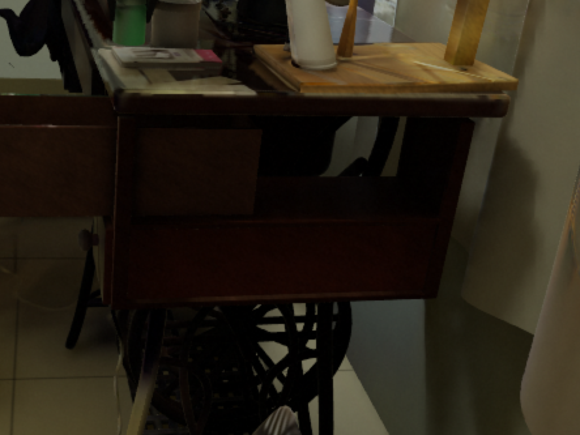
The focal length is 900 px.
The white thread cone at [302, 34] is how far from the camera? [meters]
0.880 m
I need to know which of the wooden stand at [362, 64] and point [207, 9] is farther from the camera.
Point [207, 9]
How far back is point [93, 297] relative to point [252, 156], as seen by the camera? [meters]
0.816 m
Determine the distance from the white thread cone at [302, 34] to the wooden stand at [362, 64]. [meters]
0.084 m
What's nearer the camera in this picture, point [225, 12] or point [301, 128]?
Point [225, 12]
